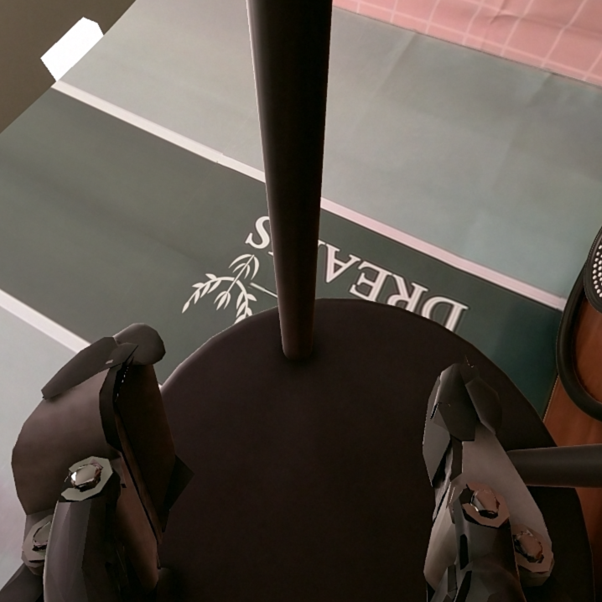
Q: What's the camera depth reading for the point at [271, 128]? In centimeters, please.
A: 12.0
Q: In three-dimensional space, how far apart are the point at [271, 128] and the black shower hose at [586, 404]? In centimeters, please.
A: 35.6
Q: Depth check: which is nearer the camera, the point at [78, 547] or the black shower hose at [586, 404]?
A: point at [78, 547]
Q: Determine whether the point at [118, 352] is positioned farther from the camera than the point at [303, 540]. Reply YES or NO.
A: NO
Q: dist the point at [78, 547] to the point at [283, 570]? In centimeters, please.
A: 22.1
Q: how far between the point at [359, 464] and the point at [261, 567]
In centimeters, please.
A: 8.7
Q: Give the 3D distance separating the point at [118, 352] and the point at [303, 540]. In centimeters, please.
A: 21.2
